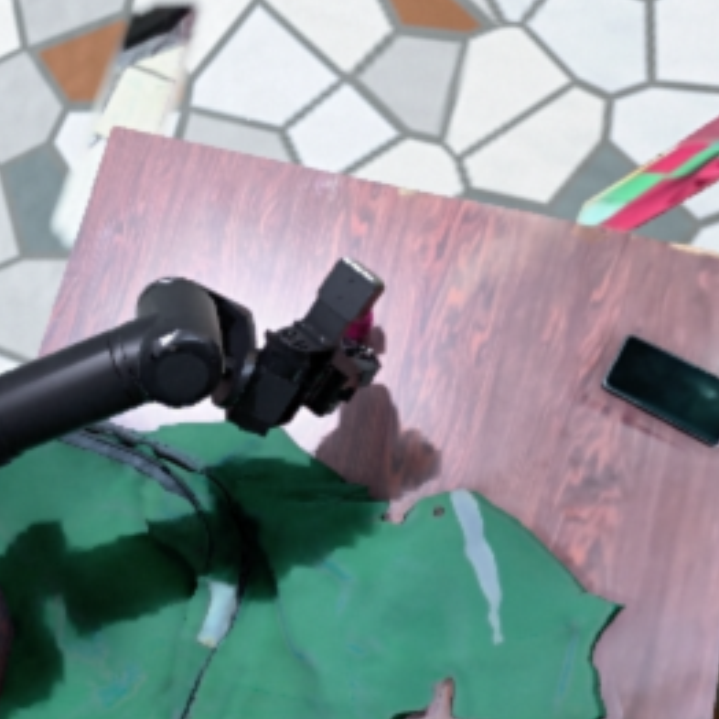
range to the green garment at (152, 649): 122cm
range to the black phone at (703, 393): 130cm
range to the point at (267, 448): 129cm
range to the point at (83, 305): 136cm
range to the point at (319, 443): 130cm
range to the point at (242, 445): 129cm
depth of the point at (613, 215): 139cm
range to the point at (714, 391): 131cm
